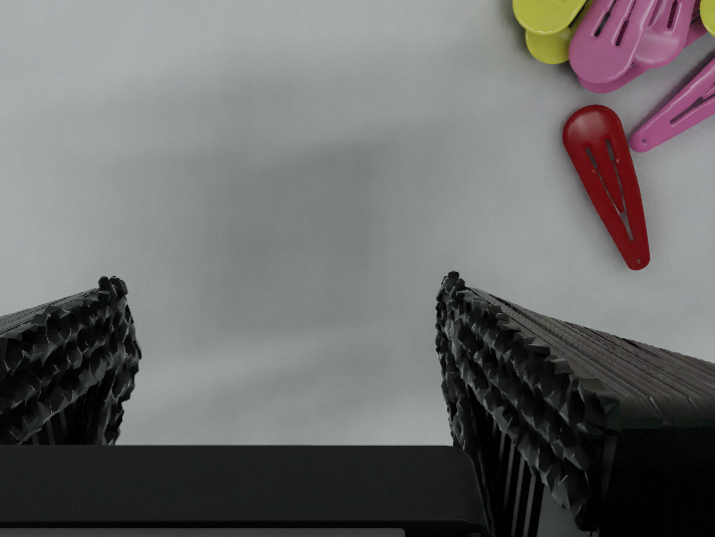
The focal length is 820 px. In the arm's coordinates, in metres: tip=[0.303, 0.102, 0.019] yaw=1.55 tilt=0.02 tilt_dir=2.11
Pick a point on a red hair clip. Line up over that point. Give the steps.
Red hair clip: at (579, 131)
Where the gripper would land: (295, 206)
Offset right in the image ≈ 0.064 m
Offset up in the image ≈ 0.019 m
Image right, in the arm's axes = (cos(yaw), sin(yaw)) = (cos(1.55), sin(1.55)) = (0.021, 1.000)
Image up, in the arm's axes = (-sin(yaw), cos(yaw)) = (-1.000, 0.021)
Move = offset right × image right + offset up × image up = 0.064 × (0.021, 1.000) + 0.019 × (-1.000, 0.021) = (-0.018, 0.064) m
Goal = tip + move = (0.303, 0.102) + (-0.018, 0.064) = (0.285, 0.166) m
Distance to move = √((-0.018)² + 0.064²) = 0.066 m
Lined up already (within 0.02 m)? 0.066 ≥ 0.02, so no
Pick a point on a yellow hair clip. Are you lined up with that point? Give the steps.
Yellow hair clip: at (543, 12)
Where the gripper would land: (295, 206)
Offset right in the image ≈ 0.051 m
Offset up in the image ≈ 0.046 m
Image right, in the arm's axes = (cos(yaw), sin(yaw)) = (cos(1.55), sin(1.55)) = (0.021, 1.000)
Image up, in the arm's axes = (-sin(yaw), cos(yaw)) = (-1.000, 0.021)
Move = offset right × image right + offset up × image up = 0.051 × (0.021, 1.000) + 0.046 × (-1.000, 0.021) = (-0.045, 0.052) m
Goal = tip + move = (0.303, 0.102) + (-0.045, 0.052) = (0.258, 0.154) m
Distance to move = √((-0.045)² + 0.052²) = 0.069 m
Lined up (within 0.02 m)? 0.069 ≥ 0.02, so no
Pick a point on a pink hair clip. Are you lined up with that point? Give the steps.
Pink hair clip: at (655, 129)
Where the gripper would land: (295, 206)
Offset right in the image ≈ 0.081 m
Offset up in the image ≈ 0.020 m
Image right, in the arm's axes = (cos(yaw), sin(yaw)) = (cos(1.55), sin(1.55)) = (0.021, 1.000)
Image up, in the arm's axes = (-sin(yaw), cos(yaw)) = (-1.000, 0.021)
Move = offset right × image right + offset up × image up = 0.081 × (0.021, 1.000) + 0.020 × (-1.000, 0.021) = (-0.018, 0.081) m
Goal = tip + move = (0.303, 0.102) + (-0.018, 0.081) = (0.285, 0.183) m
Distance to move = √((-0.018)² + 0.081²) = 0.083 m
Lined up (within 0.02 m)? 0.083 ≥ 0.02, so no
